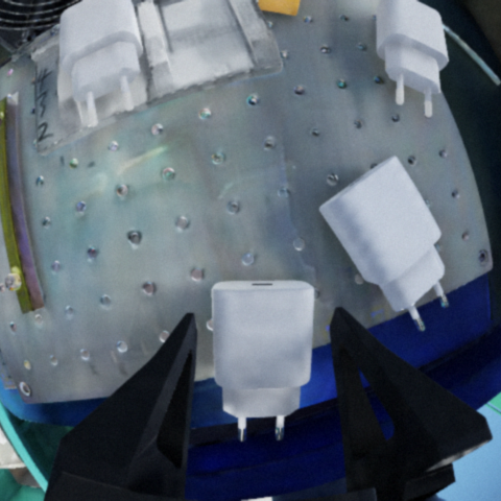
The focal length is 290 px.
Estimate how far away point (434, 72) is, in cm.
10.9
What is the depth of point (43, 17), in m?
0.11
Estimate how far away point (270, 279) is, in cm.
13.3
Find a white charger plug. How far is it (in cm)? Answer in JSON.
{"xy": [263, 333], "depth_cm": 10.4}
